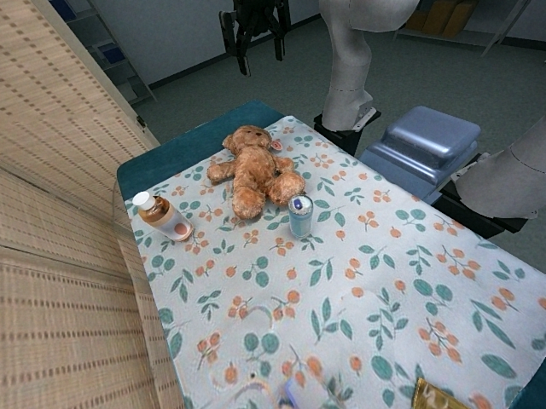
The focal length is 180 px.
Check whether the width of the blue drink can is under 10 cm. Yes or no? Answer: Yes.
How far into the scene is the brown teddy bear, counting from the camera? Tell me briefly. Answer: Depth: 54.3 cm.
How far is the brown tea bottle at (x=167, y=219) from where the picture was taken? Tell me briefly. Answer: Approximately 43.9 cm.
